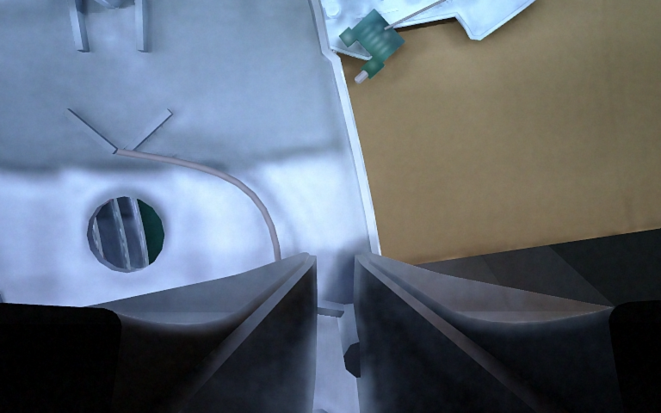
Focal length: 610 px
Operator: Depth of point (128, 193) from the viewer?
Robot: 109 millimeters
Operator: Find the distance between point (102, 100) and the camera.
Robot: 106 millimeters
Operator: Taking 200 millimeters as the threshold, is point (373, 240) beyond it from the camera? (Y/N)
Robot: N
Operator: Distance from camera: which is greater, point (591, 200) or point (123, 105)?
Robot: Point (591, 200)
Operator: Would point (484, 114) be farther from the viewpoint than point (285, 207)? (Y/N)
Robot: Y
Operator: how far is it point (102, 100) to point (591, 200)
Robot: 240 millimeters
Operator: Tell me how far it is between point (123, 105) and point (128, 193).
Robot: 16 millimeters
Operator: What's the distance between point (373, 240) and point (285, 207)?
Robot: 18 millimeters
